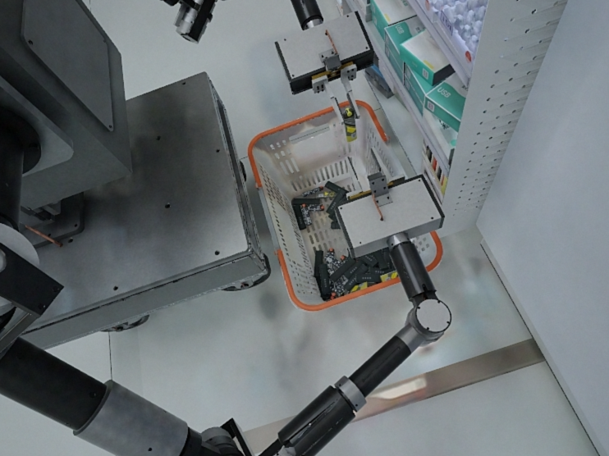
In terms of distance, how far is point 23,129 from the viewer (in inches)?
18.55

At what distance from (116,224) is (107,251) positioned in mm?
60

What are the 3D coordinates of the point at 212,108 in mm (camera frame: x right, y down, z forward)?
(-210, -274, 938)

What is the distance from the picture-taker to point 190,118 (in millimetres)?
938

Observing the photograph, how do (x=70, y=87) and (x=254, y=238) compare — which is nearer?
(x=70, y=87)

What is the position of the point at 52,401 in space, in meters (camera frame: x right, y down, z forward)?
(-0.271, 0.187, 0.441)

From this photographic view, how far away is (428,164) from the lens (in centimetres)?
88.1

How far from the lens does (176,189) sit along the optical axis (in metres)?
0.859

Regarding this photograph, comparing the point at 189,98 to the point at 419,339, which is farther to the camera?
the point at 189,98

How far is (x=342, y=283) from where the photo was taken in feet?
3.510

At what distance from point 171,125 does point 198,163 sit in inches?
5.44

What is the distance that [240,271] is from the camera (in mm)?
832

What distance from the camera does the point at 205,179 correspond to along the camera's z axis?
33.67 inches

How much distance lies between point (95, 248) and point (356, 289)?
0.608m

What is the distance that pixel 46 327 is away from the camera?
80.9 centimetres

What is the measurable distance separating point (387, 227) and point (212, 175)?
406 millimetres

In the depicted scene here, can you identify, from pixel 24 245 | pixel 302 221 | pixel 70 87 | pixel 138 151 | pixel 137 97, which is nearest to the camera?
pixel 24 245
